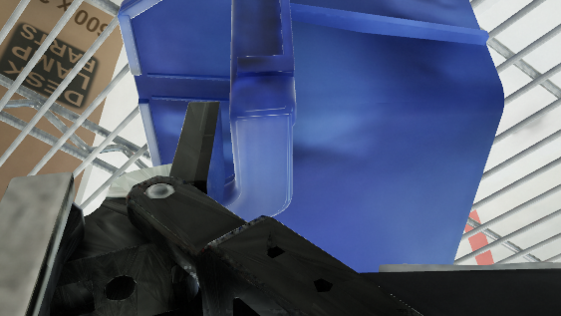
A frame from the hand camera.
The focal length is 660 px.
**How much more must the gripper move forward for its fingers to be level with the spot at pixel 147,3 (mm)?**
Around 131 mm

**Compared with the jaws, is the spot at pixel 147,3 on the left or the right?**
Left

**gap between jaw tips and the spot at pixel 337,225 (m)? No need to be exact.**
Around 0.06 m

